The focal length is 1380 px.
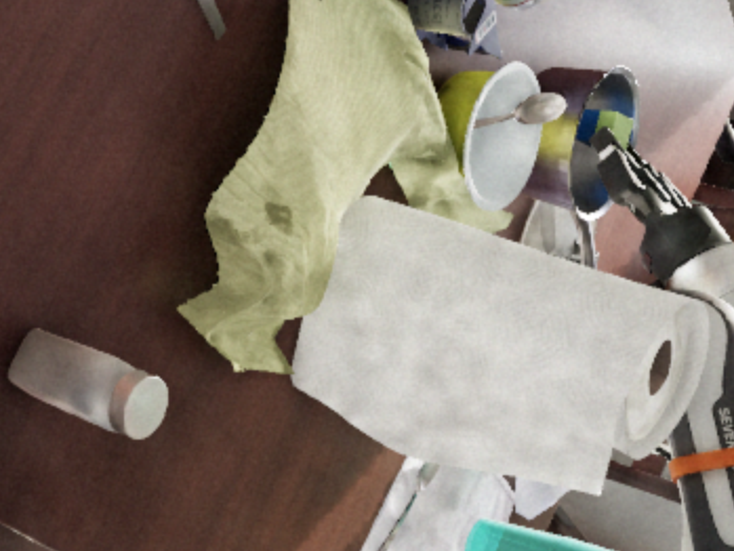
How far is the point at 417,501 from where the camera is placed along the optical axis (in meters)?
1.439

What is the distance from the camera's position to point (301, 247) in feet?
3.340

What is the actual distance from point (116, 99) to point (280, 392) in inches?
13.70

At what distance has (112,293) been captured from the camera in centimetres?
96.5

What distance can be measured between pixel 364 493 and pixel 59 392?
535 mm

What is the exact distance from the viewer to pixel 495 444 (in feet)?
3.733

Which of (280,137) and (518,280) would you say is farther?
(518,280)

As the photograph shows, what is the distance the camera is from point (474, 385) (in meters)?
1.093

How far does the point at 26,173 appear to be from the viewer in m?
0.868

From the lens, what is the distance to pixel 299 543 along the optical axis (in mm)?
1265

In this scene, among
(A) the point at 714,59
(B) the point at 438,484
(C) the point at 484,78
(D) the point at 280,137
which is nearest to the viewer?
(D) the point at 280,137

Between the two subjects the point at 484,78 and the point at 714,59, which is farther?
the point at 714,59

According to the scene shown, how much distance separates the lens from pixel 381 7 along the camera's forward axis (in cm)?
112.4

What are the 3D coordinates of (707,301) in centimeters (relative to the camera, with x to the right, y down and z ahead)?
(28.0, 2.2, 118.4)

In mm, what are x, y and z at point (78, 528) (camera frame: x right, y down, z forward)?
(-211, 186, 994)

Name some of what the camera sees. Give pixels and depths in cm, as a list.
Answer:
- yellow-green cloth [329,91]: 104.0 cm
- paper towel roll [476,308]: 107.6 cm

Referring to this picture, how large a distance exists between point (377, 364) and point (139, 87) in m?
0.337

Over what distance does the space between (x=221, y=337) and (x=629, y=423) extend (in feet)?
1.012
